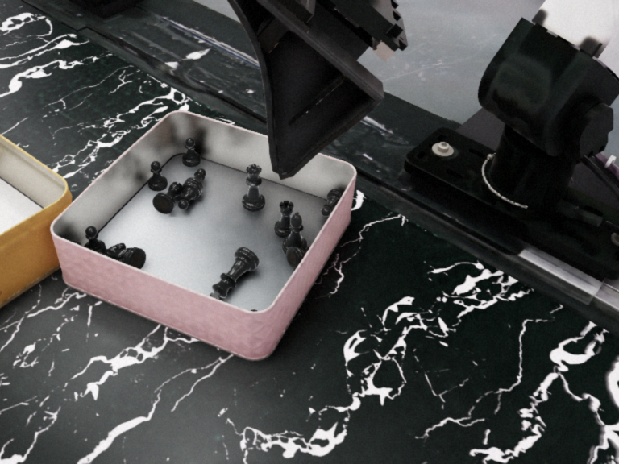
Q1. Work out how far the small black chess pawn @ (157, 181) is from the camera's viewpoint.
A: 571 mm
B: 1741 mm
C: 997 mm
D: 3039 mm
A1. A: 571 mm

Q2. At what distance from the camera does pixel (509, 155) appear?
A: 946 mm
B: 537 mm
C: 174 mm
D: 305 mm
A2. B: 537 mm

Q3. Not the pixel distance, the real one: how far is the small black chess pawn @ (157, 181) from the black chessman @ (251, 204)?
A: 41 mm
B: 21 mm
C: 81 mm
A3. C: 81 mm

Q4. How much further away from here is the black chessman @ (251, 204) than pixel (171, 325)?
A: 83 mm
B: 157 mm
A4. A: 83 mm

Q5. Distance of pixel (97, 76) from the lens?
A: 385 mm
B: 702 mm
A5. B: 702 mm

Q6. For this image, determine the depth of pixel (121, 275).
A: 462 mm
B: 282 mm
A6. A: 462 mm

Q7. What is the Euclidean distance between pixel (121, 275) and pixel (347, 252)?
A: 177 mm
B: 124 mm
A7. A: 177 mm

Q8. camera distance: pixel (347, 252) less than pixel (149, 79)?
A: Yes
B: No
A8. A: Yes

